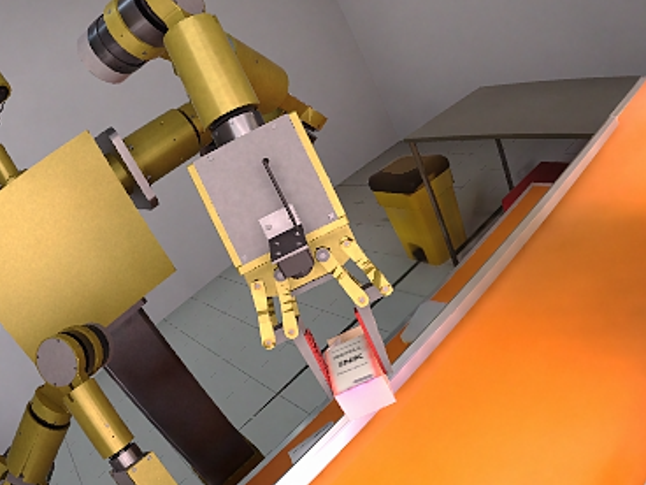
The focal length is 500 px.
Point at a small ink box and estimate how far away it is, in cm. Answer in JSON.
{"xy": [355, 368], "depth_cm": 39.1}
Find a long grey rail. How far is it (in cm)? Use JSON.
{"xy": [469, 294], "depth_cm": 53.3}
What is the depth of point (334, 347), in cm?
43.3
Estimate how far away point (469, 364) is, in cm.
47.3
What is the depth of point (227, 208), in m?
0.36
